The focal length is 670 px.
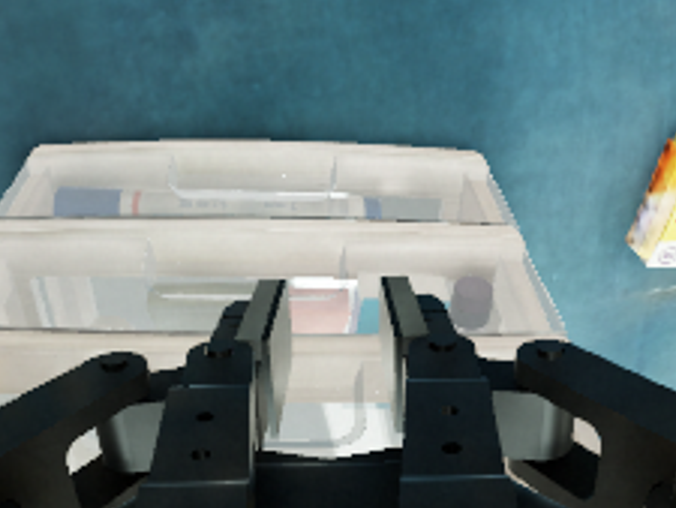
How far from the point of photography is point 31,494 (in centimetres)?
9.0

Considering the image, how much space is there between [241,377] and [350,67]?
0.633 feet

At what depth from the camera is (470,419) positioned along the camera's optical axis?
8.5cm

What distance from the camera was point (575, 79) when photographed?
28.2 centimetres

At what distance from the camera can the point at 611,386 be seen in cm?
9.9

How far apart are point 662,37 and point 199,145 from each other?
21.7 cm

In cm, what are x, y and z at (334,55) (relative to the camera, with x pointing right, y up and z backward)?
(-0.2, 8.2, -27.0)

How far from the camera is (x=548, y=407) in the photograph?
109mm

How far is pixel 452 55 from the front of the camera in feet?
0.895

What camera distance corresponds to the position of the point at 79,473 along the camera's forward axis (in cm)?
11.3

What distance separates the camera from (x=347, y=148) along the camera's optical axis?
28.9cm

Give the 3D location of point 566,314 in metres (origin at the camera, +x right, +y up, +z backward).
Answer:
(0.131, -0.037, -0.371)

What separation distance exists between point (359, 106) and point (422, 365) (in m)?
0.192

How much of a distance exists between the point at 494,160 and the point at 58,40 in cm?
20.5

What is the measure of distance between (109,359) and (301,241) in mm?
134

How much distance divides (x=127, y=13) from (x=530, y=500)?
24.4cm

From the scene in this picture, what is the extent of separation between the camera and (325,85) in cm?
27.8

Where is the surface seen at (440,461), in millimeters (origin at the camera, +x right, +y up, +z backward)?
(12, -25, -77)

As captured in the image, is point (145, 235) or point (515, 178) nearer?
point (145, 235)
